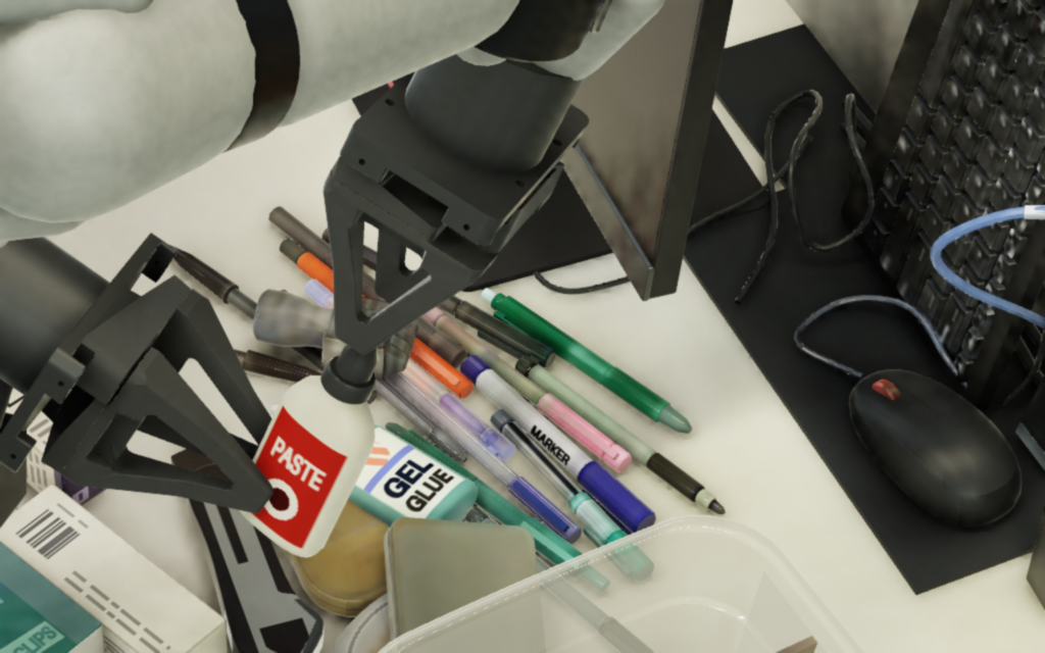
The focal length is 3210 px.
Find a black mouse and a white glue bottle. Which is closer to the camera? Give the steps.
Black mouse: pixel (985, 487), depth ≈ 150.3 cm
White glue bottle: pixel (299, 458), depth ≈ 127.2 cm
Compare the depths: 127.2 < 150.3
Closer to the camera: white glue bottle
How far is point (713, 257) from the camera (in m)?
1.625
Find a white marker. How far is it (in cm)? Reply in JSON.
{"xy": [510, 399], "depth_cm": 154.5}
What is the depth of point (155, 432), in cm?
132.0
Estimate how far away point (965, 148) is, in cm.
152.2
